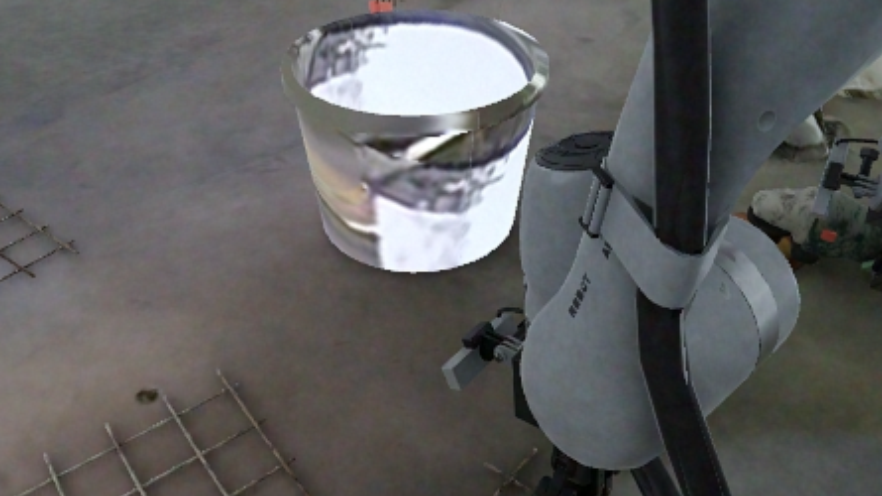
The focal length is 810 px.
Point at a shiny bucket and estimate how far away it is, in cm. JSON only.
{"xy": [458, 84], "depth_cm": 111.4}
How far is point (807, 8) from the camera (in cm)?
31.8
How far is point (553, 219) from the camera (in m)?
0.503
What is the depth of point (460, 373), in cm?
64.3
